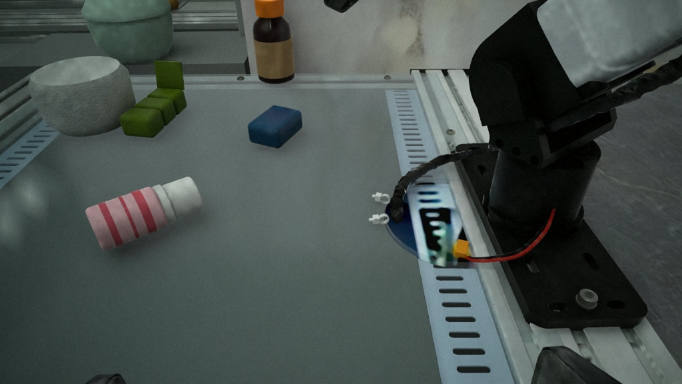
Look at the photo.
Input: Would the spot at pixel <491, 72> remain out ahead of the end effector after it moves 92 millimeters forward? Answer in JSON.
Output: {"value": true}
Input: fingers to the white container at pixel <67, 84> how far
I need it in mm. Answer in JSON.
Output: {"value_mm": 417}
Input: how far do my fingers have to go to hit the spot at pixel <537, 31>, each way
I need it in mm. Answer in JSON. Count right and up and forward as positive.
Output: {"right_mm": 121, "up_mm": 46, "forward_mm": 177}
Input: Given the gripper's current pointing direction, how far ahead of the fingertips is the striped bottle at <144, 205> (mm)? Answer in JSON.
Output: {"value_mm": 195}
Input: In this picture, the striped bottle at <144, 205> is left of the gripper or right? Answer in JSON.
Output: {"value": "left"}
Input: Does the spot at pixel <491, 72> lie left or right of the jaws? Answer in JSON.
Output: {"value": "right"}
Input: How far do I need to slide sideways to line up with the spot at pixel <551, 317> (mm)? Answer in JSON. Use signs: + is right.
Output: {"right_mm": 131}
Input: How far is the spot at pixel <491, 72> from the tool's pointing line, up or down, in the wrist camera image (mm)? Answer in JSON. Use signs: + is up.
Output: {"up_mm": 22}
